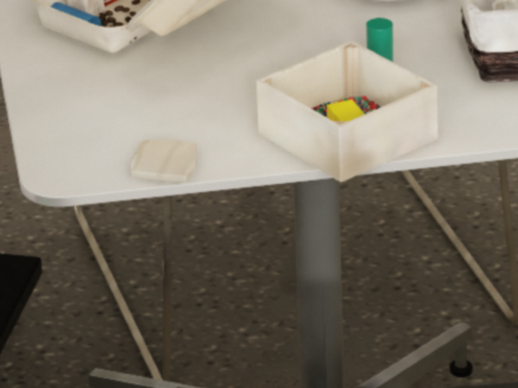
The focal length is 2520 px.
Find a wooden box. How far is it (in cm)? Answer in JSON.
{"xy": [334, 78], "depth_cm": 266.9}
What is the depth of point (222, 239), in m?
3.795
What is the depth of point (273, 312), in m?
3.609
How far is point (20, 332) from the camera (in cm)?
360.7
